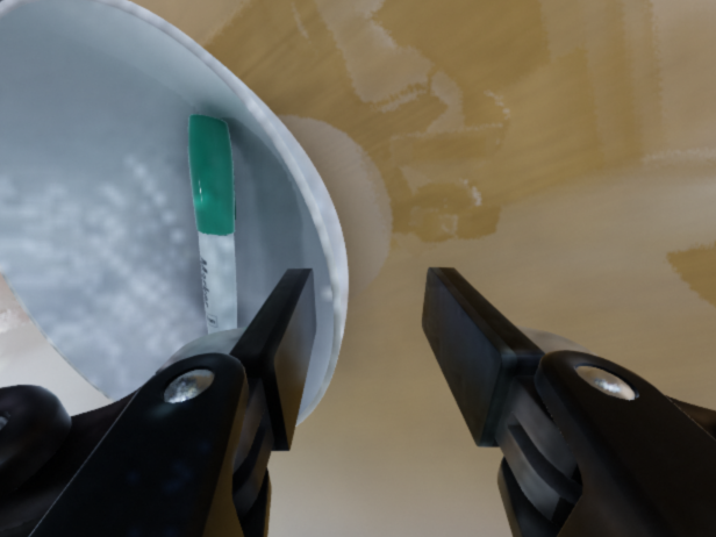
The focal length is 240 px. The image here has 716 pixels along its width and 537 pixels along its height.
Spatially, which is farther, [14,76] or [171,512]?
[14,76]

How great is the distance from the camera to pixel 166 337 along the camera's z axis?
0.157m

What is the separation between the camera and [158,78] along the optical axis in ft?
0.310

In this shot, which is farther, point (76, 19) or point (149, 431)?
point (76, 19)

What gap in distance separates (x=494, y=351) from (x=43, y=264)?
0.686 ft

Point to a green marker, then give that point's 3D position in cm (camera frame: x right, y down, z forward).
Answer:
(219, 272), at (-7.4, 0.2, 12.5)

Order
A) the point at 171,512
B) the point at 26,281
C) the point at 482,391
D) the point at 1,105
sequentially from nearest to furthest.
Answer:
1. the point at 171,512
2. the point at 482,391
3. the point at 1,105
4. the point at 26,281

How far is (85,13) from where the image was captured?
0.065 meters

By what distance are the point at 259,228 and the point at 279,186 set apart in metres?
0.031

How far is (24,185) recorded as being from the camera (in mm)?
110

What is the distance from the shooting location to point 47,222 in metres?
0.121

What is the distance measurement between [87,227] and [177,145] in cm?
7.2

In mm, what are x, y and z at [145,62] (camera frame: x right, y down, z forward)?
(-79, -76, 86)

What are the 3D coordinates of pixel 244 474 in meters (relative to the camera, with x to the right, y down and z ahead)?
(-0.016, 0.029, 0.033)

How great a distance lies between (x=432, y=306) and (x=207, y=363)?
0.055m

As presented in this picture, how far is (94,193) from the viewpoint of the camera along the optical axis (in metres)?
0.130

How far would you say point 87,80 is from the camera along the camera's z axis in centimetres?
9.3

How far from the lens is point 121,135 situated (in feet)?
0.389
